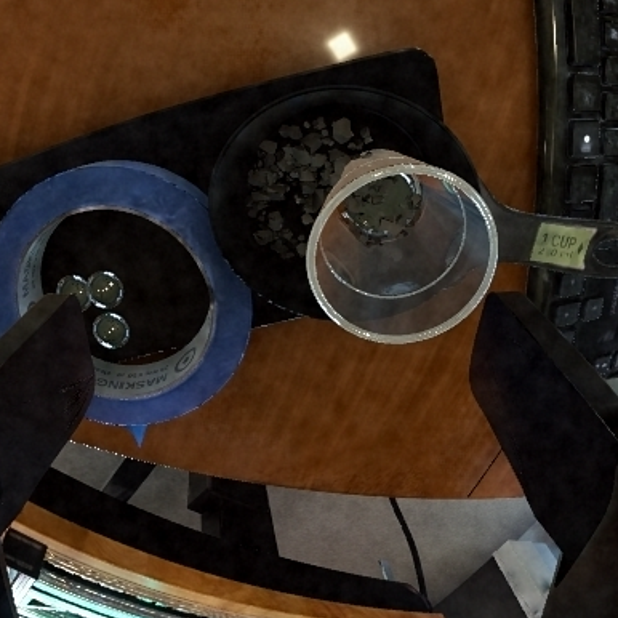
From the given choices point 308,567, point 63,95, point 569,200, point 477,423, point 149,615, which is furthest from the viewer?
point 308,567

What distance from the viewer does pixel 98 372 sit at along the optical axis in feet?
0.618

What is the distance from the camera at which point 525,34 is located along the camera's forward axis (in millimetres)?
182

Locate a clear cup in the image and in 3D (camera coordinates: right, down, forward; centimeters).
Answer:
(402,274), at (3.1, -1.1, 15.2)

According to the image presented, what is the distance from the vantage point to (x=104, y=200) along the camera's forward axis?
0.148 metres

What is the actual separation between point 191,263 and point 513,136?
16.6 cm

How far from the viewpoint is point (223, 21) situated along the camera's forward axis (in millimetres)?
161

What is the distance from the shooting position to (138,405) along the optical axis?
18.1cm

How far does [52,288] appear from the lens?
0.619ft

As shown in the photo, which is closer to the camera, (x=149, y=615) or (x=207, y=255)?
(x=207, y=255)

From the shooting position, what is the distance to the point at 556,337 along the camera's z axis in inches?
2.48

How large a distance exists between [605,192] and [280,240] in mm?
177

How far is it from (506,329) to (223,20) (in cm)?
16.4

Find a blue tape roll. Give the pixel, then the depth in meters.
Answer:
(162, 200), 0.152 meters

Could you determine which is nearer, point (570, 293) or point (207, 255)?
point (207, 255)

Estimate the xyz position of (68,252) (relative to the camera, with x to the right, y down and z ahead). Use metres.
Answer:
(-0.106, -0.022, 0.184)

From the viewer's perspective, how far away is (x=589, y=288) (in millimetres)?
239

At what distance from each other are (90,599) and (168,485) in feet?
3.363

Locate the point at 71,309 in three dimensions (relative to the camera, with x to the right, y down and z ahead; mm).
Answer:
(-42, 1, 76)
